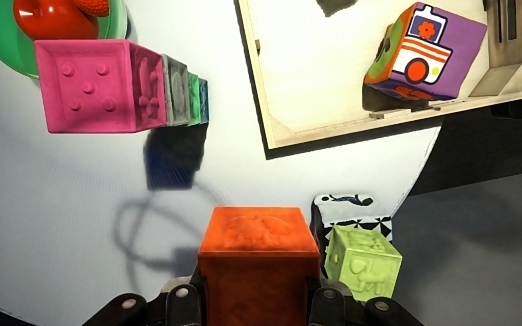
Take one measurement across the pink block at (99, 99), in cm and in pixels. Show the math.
Actual size ~ 5.3 cm
Edge pixels: (99, 39), (100, 133)
Apparent size = sqrt((100 - 99)**2 + (133 - 39)**2) = 94 px
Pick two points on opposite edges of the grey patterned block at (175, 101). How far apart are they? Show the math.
Actual size ~ 5.4 cm
Edge pixels: (174, 58), (176, 125)
Apparent size = sqrt((176 - 174)**2 + (125 - 58)**2) = 67 px
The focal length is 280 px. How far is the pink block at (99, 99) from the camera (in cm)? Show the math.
Depth = focal length * actual size / apparent size = 280 * 5.3 / 94 = 15.8 cm
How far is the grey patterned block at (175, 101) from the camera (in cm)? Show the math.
Depth = focal length * actual size / apparent size = 280 * 5.4 / 67 = 22.6 cm
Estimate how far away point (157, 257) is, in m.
0.425
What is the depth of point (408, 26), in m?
0.277
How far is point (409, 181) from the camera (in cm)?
39.1
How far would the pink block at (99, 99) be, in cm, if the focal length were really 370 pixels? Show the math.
Depth = focal length * actual size / apparent size = 370 * 5.3 / 94 = 20.9 cm
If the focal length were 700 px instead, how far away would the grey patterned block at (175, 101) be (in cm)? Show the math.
Depth = focal length * actual size / apparent size = 700 * 5.4 / 67 = 56.4 cm
